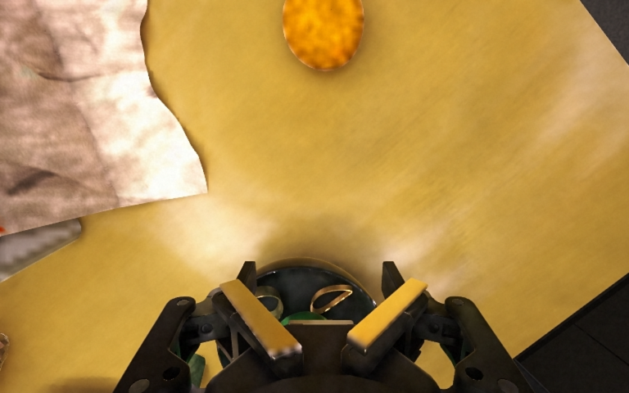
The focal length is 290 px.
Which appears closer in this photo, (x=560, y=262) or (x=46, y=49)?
(x=46, y=49)

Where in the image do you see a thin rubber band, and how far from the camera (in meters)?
(350, 291), 0.319 meters

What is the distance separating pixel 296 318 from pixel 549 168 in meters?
0.317

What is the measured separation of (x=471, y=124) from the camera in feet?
0.994

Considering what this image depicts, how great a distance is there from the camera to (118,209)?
1.080ft

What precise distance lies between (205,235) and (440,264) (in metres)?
0.275

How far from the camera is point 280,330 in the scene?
0.371 ft

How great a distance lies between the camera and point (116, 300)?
1.167 feet

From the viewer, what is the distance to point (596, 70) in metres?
0.290

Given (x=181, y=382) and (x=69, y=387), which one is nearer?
(x=181, y=382)

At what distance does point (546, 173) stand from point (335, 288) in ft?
0.857

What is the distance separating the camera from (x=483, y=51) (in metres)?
0.287

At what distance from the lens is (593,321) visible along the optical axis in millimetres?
1351

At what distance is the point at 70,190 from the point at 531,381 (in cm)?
67.8

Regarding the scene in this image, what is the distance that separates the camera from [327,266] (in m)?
0.280

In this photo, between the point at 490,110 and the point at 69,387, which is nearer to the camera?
the point at 490,110

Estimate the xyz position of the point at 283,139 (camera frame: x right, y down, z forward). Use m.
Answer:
(-0.033, -0.061, 0.309)

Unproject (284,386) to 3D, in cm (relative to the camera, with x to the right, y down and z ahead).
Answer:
(-0.7, 4.7, 7.2)
